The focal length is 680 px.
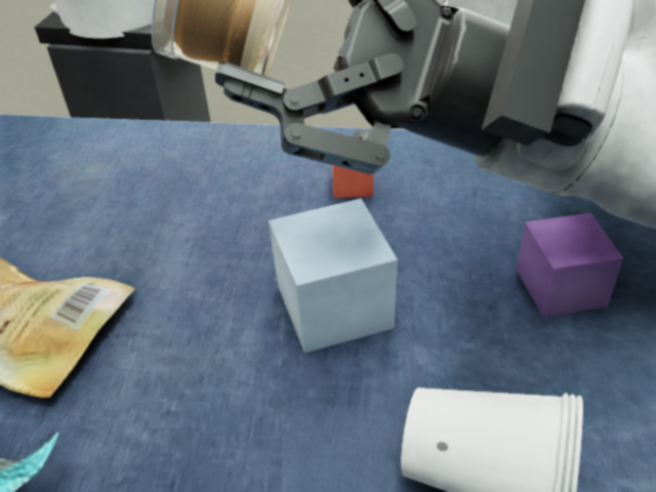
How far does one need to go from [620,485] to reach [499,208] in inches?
10.12

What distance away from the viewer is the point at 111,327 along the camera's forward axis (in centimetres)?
50.4

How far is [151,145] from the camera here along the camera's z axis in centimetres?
68.4

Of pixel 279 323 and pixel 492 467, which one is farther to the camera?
pixel 279 323

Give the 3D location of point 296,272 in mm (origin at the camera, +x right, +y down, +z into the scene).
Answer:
(-20, 17, 441)

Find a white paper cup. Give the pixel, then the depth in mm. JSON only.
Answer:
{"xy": [534, 447], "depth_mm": 350}

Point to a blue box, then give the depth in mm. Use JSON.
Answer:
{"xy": [341, 270], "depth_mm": 440}

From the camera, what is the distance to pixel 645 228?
0.559m

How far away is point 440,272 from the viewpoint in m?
0.532

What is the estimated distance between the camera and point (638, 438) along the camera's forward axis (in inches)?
16.45

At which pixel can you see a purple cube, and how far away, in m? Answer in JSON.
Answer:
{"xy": [577, 249], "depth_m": 0.472}

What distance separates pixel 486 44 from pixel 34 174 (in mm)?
469

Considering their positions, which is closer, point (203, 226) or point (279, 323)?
point (279, 323)

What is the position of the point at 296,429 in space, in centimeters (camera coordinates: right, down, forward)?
(-2.0, 11.7, 43.3)

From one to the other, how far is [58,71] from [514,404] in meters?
0.752

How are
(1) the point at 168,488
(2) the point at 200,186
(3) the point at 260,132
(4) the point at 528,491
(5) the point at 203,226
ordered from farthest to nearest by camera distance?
1. (3) the point at 260,132
2. (2) the point at 200,186
3. (5) the point at 203,226
4. (1) the point at 168,488
5. (4) the point at 528,491

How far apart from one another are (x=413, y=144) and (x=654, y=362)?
0.304 meters

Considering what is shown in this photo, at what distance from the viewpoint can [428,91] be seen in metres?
0.379

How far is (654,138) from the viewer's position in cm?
37.2

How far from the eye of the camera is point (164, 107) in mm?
897
